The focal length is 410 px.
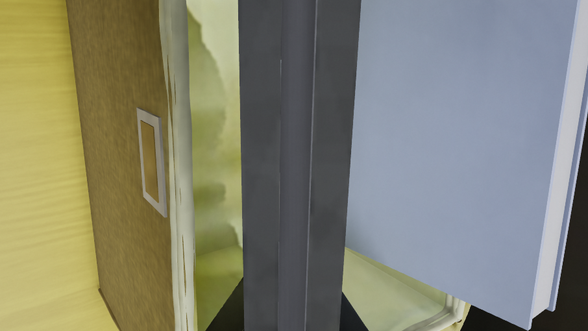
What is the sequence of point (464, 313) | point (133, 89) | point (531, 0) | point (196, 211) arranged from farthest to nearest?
point (464, 313)
point (196, 211)
point (531, 0)
point (133, 89)

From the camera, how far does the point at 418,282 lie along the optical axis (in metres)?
0.299

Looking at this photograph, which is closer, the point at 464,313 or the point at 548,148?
the point at 548,148

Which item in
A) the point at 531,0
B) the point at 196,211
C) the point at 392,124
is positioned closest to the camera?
the point at 531,0

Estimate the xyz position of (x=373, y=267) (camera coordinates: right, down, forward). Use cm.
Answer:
(6.3, 8.1, 33.1)

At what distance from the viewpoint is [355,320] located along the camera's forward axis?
0.230 ft

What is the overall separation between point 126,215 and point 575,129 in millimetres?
219

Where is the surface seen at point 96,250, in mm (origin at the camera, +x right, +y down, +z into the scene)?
(-138, 59, 285)

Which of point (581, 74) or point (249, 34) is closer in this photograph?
point (249, 34)

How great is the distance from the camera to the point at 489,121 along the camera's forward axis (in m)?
0.209

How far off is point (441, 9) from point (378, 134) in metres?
0.082

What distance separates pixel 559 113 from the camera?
0.183m

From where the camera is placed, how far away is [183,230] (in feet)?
0.450

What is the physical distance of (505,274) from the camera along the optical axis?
0.705 ft

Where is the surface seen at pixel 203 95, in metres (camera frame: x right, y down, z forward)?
(-0.067, -0.052, 0.305)

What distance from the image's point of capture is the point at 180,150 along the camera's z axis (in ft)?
0.422

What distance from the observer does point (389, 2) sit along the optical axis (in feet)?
0.808

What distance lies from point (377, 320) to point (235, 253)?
0.427 feet

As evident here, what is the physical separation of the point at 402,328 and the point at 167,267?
0.170 meters

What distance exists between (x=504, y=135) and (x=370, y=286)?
0.152 meters

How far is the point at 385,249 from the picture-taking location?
0.280 meters

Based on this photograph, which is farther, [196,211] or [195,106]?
[196,211]

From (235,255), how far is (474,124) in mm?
212
